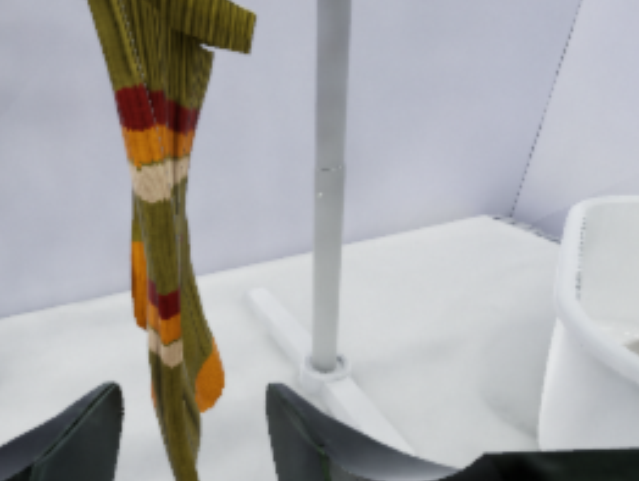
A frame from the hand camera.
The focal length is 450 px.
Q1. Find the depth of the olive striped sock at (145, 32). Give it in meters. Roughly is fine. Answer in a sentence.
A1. The distance between the camera and the olive striped sock at (145, 32) comes out to 0.11 m.

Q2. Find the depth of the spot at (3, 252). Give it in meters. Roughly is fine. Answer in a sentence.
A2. The distance between the camera and the spot at (3, 252) comes out to 0.51 m.

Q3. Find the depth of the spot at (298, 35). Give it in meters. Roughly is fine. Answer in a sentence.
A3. The distance between the camera and the spot at (298, 35) comes out to 0.65 m.

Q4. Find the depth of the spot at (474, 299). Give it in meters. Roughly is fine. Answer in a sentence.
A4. The distance between the camera and the spot at (474, 299) comes out to 0.65 m.

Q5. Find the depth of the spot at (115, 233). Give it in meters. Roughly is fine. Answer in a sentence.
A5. The distance between the camera and the spot at (115, 233) comes out to 0.58 m.

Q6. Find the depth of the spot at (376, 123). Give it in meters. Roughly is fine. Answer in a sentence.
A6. The distance between the camera and the spot at (376, 123) comes out to 0.76 m.

